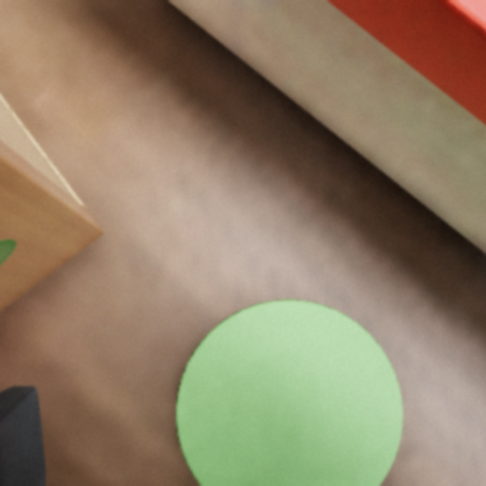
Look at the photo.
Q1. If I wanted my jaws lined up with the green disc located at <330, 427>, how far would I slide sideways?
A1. 1.3 cm to the right

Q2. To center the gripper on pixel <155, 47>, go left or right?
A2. Left

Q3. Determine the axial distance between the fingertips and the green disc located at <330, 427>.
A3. 5.3 cm

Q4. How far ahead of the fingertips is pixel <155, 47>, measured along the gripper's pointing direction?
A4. 9.3 cm

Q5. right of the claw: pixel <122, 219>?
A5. No

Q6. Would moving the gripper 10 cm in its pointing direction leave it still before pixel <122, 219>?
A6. No

